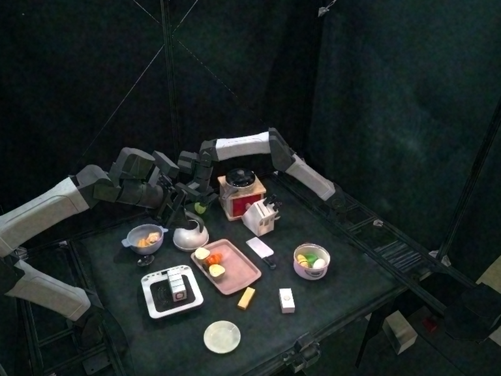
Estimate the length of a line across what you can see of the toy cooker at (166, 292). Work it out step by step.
Physical span ≈ 15.3 cm
Edge pixels: (145, 300), (196, 283)
Span in pixels = √((196 - 145)² + (300 - 283)²) = 54 px
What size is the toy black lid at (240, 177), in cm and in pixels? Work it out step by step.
Physical span ≈ 11.3 cm
Edge pixels: (225, 177), (255, 177)
Span in pixels = 255 - 225 = 30 px
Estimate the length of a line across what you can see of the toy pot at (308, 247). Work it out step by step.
Physical span ≈ 12.3 cm
Edge pixels: (304, 278), (316, 244)
Span in pixels = √((316 - 304)² + (278 - 244)²) = 36 px
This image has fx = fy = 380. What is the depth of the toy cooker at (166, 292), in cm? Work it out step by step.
Depth = focal length × physical span / span in pixels = 380 × 15.3 / 54 = 107.7 cm
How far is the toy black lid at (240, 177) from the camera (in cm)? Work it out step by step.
Depth = focal length × physical span / span in pixels = 380 × 11.3 / 30 = 143.1 cm
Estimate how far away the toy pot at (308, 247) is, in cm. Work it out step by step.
Depth = focal length × physical span / span in pixels = 380 × 12.3 / 36 = 129.8 cm
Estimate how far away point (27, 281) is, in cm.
77.2
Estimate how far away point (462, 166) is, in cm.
112.8
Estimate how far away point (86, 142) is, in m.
1.193
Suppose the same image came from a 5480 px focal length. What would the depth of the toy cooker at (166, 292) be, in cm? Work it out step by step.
Depth = focal length × physical span / span in pixels = 5480 × 15.3 / 54 = 1552.7 cm
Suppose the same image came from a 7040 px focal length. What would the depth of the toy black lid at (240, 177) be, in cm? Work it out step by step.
Depth = focal length × physical span / span in pixels = 7040 × 11.3 / 30 = 2651.7 cm
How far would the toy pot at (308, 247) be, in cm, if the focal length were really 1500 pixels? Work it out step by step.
Depth = focal length × physical span / span in pixels = 1500 × 12.3 / 36 = 512.5 cm
